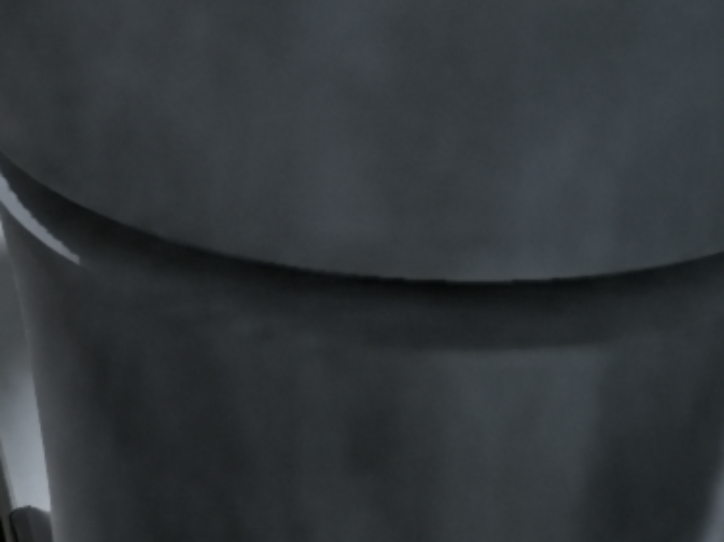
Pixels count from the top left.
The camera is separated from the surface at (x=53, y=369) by 82 millimeters.
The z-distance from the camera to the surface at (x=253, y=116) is 60 millimeters.
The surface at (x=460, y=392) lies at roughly 69 millimeters from the camera.
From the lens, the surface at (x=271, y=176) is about 61 millimeters away.
